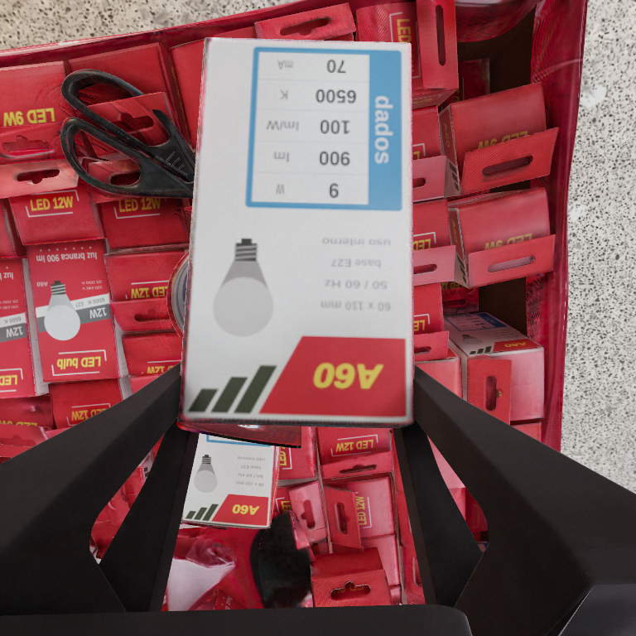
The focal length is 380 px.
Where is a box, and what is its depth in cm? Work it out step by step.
Location: (267, 268)
Edges: (294, 447), (305, 39)
Size in the image = √((305 - 294)² + (447 - 39)²) = 408 px
True size ≈ 11.4 cm
Depth = focal length · true size / size in the image = 380 · 11.4 / 408 = 10.6 cm
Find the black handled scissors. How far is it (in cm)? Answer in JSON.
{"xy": [173, 152], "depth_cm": 23.8}
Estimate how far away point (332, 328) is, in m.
0.097
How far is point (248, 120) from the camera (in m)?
0.105
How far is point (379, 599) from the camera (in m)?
0.286
